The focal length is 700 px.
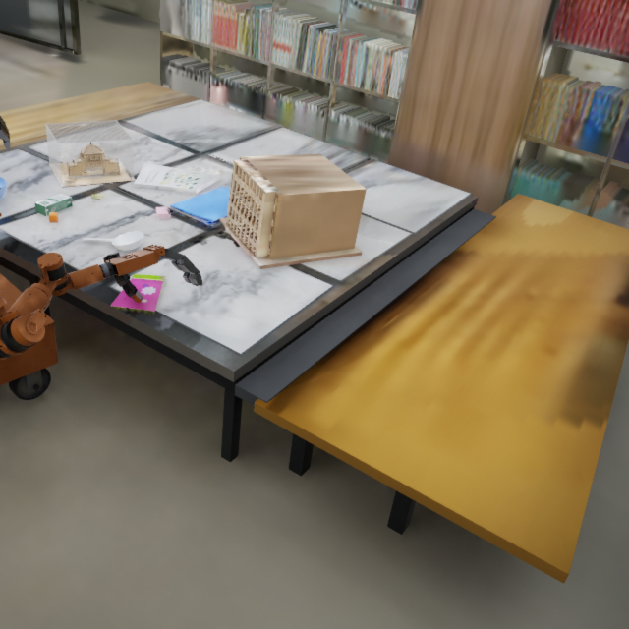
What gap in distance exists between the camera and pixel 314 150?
3.56 metres

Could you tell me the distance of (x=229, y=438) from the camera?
213.6cm

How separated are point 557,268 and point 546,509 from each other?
1.38 m

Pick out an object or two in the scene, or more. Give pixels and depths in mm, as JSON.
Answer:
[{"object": "white book", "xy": [159, 181], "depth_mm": 2973}, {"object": "blue folder", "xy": [211, 206], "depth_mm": 2839}, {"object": "flat pink packet", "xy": [147, 285], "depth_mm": 2290}, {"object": "green white box", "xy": [56, 204], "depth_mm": 2652}, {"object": "clear display case", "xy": [73, 164], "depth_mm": 2839}, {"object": "wooden box", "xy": [287, 200], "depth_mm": 2398}]

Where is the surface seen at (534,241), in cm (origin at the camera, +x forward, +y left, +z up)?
(306.8, -96.0, 32.0)

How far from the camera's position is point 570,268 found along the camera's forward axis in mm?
2881

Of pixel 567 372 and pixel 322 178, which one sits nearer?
pixel 567 372

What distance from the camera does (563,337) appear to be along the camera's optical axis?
2424 mm

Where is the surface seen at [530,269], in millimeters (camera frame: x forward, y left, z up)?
(2832, -870, 180)

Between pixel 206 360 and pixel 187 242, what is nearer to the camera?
pixel 206 360

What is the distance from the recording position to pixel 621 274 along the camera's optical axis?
9.476ft

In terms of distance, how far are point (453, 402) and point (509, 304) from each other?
0.68m

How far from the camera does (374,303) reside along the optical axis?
8.096ft

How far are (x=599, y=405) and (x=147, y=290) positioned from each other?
4.752 feet

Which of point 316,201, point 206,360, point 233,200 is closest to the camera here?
point 206,360

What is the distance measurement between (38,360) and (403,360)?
1.14 meters

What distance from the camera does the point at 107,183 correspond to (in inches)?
115.83

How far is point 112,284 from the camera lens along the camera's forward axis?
2.28m
